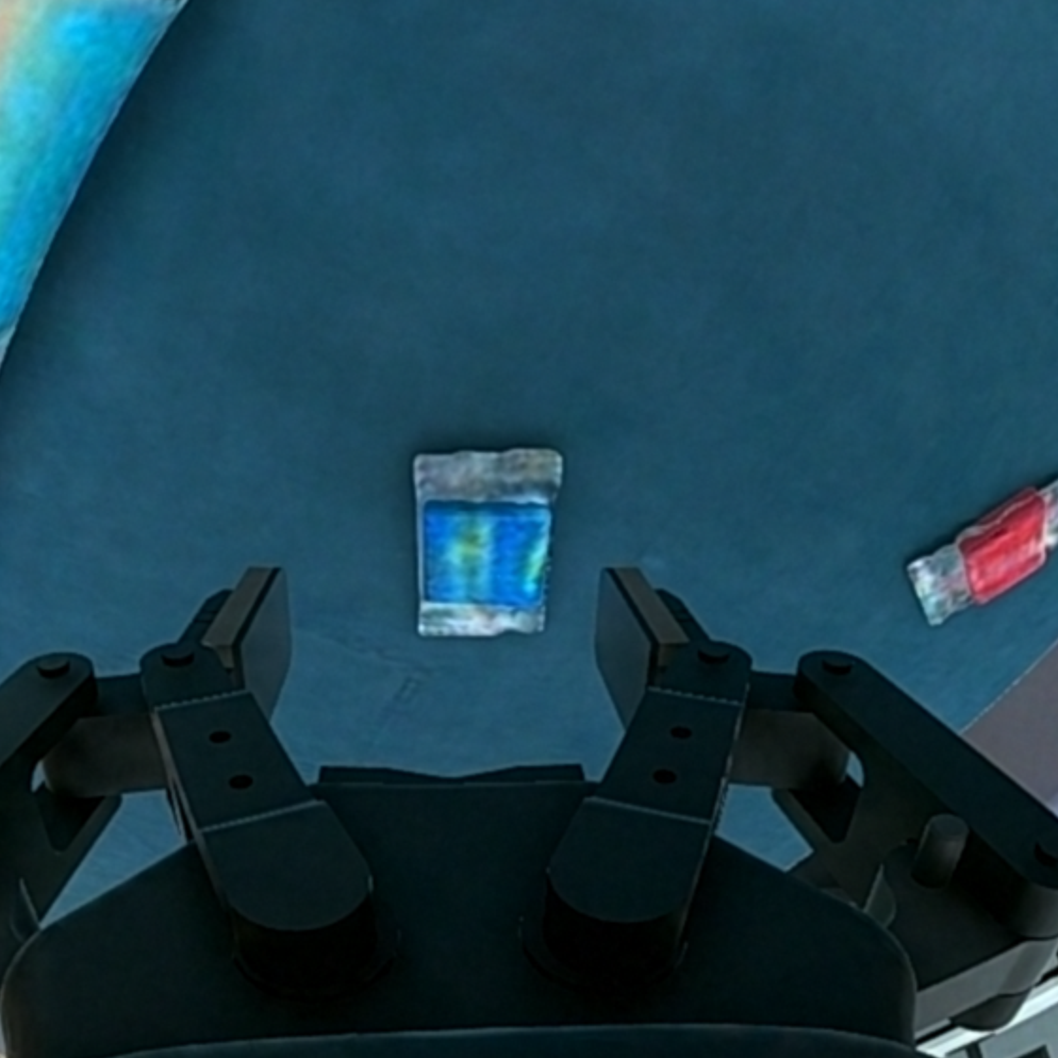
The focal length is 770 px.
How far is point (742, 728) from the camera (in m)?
0.105
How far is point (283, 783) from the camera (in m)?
0.071
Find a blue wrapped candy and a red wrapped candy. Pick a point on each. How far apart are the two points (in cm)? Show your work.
Blue wrapped candy: pixel (489, 532), depth ≈ 20.7 cm
Red wrapped candy: pixel (972, 559), depth ≈ 23.0 cm
Gap in the image plane ≈ 16.6 cm
Depth gap = 23.0 − 20.7 = 2.3 cm
Straight-line distance = √(gap in the image plane² + depth gap²) = √(16.6² + 2.3²) = 16.8 cm
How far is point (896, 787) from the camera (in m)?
0.080
